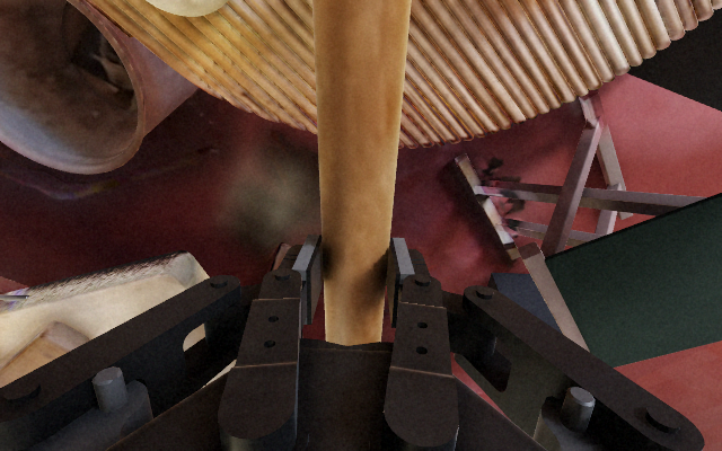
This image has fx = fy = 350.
Point x=526, y=345 lies at roughly 8.5 centimeters from the camera.
The depth at the dark furniture at x=616, y=320 is 44.3 centimeters.
In this image, the depth of point x=302, y=301 is roughly 11.6 centimeters.
From the lens, the wooden rolling pin at x=350, y=164 is about 11.3 centimeters away.
Point x=323, y=74 appears at a camera distance of 10.3 centimeters.
The actual distance between the dark furniture at x=616, y=320 and point x=284, y=347 is close to 51.2 centimeters.
In this photo, of point x=284, y=347 and point x=227, y=76, the one closer to the camera is point x=284, y=347.
